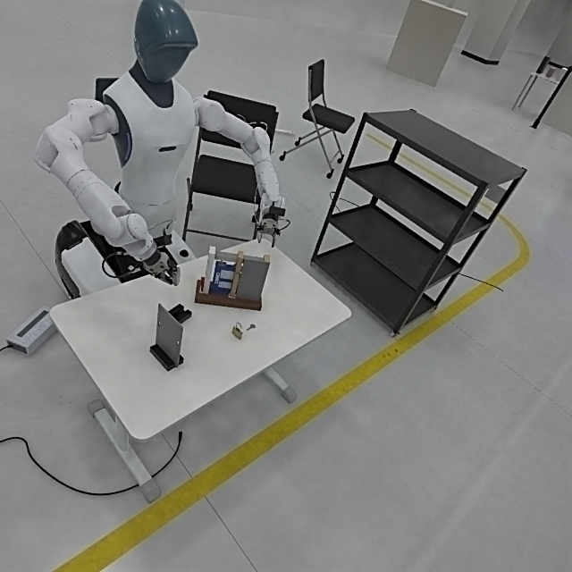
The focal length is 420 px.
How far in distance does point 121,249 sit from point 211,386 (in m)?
1.135

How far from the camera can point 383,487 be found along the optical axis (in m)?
1.895

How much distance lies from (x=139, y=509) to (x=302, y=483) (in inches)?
25.92

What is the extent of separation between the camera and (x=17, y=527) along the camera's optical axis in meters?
1.456

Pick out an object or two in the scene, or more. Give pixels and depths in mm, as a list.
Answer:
- charger (45, 327): 2007 mm
- wooden structure (253, 297): 1640 mm
- grey panel (170, 327): 1287 mm
- black shelving rack (365, 264): 3105 mm

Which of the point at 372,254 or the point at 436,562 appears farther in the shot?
the point at 372,254

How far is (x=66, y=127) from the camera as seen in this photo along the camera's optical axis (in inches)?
49.56

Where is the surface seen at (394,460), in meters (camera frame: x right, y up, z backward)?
(0.514, -0.827, -2.009)

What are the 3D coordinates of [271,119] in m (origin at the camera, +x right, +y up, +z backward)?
(-0.093, 1.052, -2.678)

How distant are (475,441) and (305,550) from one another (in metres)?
1.108

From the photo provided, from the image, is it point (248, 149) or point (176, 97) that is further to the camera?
point (248, 149)

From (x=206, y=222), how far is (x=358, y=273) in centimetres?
116.0

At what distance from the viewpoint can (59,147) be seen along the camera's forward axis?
3.840ft

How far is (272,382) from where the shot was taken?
2151 mm

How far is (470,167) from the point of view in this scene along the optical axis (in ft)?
6.807

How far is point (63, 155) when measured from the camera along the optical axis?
117.3cm

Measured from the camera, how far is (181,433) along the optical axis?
1839 mm

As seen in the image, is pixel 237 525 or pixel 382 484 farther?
pixel 382 484
